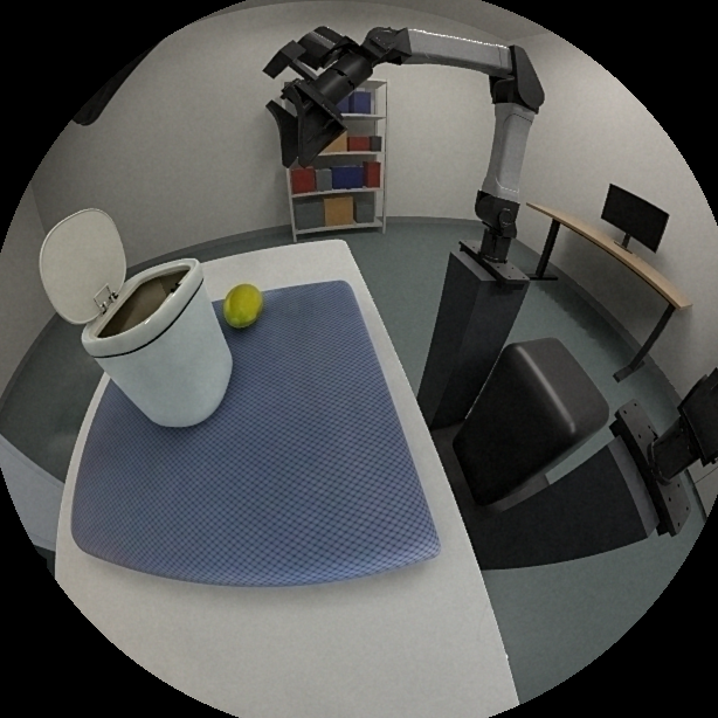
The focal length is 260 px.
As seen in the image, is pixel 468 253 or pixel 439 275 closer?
pixel 468 253

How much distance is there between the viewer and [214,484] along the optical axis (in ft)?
0.630

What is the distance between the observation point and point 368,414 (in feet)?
0.817

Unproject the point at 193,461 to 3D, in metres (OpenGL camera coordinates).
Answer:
(-0.162, -0.099, -0.206)

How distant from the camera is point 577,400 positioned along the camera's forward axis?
362 mm

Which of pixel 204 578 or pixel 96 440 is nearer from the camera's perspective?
pixel 204 578

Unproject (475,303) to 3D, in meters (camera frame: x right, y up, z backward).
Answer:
(0.237, 0.113, -0.487)

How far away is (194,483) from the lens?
7.49 inches

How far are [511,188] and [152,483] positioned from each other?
2.225 feet

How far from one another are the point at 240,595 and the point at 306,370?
0.854ft

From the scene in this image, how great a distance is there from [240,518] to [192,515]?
4.9cm

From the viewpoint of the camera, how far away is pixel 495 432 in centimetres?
53.3

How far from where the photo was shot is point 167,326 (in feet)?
0.534

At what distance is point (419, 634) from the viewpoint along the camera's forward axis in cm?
13.8

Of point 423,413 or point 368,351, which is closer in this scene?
point 368,351

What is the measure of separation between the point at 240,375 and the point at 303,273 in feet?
1.223

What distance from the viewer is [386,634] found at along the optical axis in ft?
0.463
